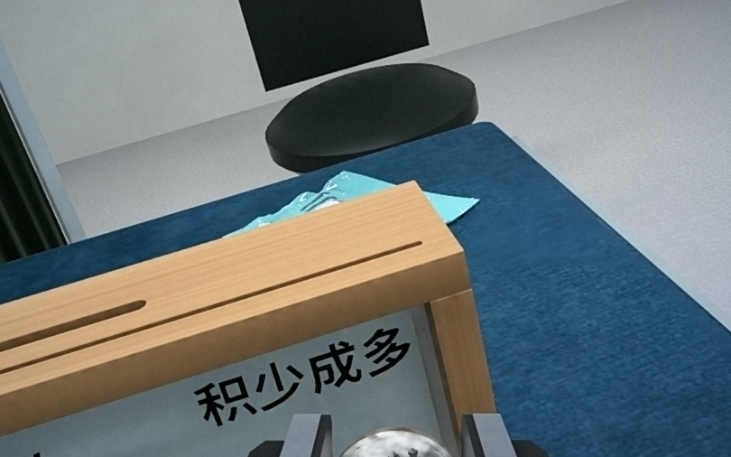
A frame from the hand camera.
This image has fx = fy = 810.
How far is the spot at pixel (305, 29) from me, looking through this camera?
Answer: 1.83 metres.
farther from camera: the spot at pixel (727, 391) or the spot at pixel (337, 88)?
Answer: The spot at pixel (337, 88).
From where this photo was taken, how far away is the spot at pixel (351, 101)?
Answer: 1.70 metres.
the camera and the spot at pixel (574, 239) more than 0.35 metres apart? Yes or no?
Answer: Yes.
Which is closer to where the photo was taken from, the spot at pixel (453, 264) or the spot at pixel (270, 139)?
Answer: The spot at pixel (453, 264).
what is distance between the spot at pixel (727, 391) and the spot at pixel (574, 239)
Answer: 0.19 metres.
